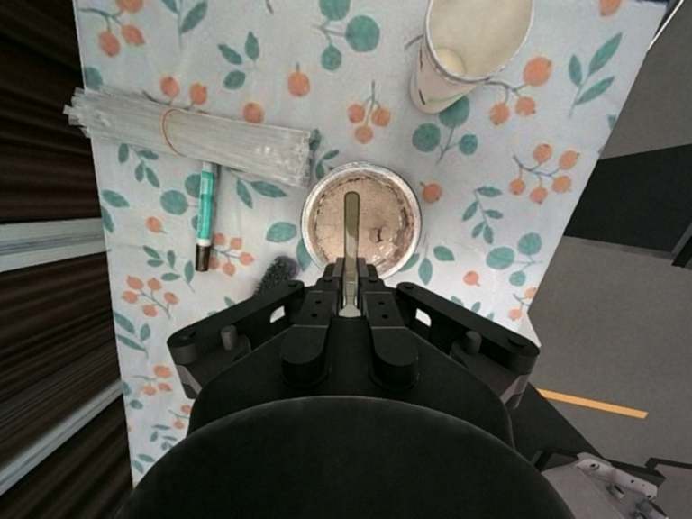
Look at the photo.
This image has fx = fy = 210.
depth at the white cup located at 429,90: 19.3 centimetres
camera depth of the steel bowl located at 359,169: 22.0 centimetres
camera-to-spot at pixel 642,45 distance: 21.6 centimetres
